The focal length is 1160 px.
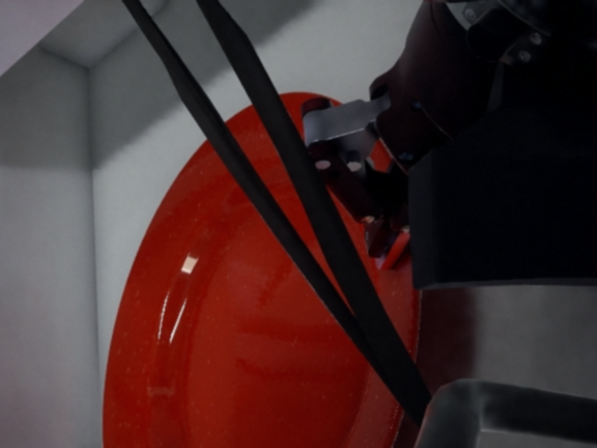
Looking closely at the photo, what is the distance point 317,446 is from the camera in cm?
54.3

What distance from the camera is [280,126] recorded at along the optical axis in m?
0.336

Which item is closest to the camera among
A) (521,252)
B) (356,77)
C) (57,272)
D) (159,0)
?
(521,252)

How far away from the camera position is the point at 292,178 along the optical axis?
1.120 feet

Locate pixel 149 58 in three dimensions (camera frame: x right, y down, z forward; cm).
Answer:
(-9.9, -11.0, 77.3)

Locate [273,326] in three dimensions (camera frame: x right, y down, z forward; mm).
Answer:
(-13, 52, 590)

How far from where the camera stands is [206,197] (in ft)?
2.133

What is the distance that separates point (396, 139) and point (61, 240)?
37.7cm

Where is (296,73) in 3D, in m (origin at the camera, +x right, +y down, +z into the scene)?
(-0.001, -0.085, 0.657)

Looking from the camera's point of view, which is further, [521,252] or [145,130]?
[145,130]

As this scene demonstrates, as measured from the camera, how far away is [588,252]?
316 millimetres

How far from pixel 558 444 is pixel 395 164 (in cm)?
13.1

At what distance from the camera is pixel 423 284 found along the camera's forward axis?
12.43 inches

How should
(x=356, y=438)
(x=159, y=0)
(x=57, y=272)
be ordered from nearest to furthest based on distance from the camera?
(x=356, y=438), (x=57, y=272), (x=159, y=0)

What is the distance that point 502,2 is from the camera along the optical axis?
323 mm

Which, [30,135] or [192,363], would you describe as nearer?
[192,363]

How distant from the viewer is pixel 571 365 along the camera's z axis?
47.6 centimetres

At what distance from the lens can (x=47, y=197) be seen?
0.745 m

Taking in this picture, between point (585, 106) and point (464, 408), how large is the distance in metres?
0.171

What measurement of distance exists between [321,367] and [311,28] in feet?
0.682

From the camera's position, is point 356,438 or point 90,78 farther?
point 90,78

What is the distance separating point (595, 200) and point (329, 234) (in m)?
0.077

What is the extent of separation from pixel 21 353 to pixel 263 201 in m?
0.374
